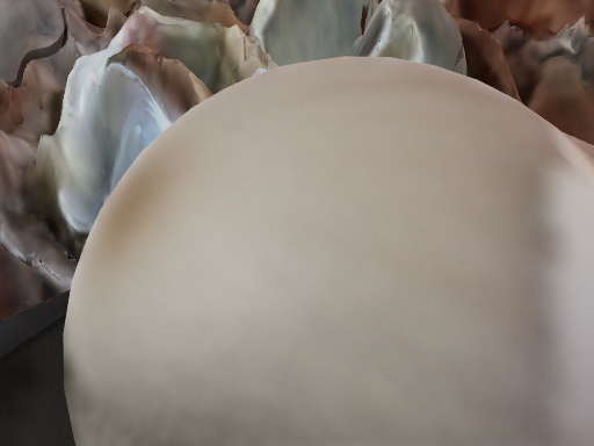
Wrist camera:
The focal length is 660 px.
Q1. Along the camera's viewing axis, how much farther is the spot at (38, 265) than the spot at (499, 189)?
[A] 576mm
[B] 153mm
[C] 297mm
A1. B

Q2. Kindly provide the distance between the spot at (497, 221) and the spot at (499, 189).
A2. 4mm

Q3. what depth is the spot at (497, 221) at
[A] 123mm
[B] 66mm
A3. B

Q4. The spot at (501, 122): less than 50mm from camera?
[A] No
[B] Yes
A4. A

